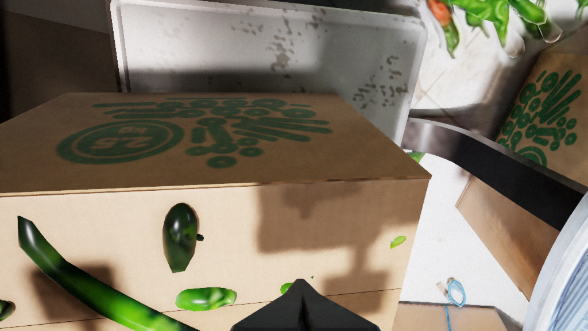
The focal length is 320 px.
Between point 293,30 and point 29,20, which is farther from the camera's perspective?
point 29,20

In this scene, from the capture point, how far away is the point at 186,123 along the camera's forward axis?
0.25 metres

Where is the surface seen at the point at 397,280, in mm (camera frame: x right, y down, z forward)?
(71, 80, 219)

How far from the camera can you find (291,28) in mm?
333

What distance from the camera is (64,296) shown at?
0.18 m

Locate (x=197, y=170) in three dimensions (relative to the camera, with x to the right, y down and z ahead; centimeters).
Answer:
(-5.5, 0.3, 18.0)

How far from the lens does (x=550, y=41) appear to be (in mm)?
474

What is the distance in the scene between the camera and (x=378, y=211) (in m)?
0.19

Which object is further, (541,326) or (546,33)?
(546,33)

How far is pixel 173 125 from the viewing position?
0.811ft

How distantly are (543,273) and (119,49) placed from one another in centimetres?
44.2

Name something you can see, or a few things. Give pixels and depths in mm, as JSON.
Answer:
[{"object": "pepper", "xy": [515, 48], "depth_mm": 458}]

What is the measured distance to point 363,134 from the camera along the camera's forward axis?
24.5cm

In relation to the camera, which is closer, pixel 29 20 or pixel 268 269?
pixel 268 269

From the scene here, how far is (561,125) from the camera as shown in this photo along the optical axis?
1.361 feet

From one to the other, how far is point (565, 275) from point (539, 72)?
36.6cm

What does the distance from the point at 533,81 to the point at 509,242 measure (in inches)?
9.98

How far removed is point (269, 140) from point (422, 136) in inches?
12.30
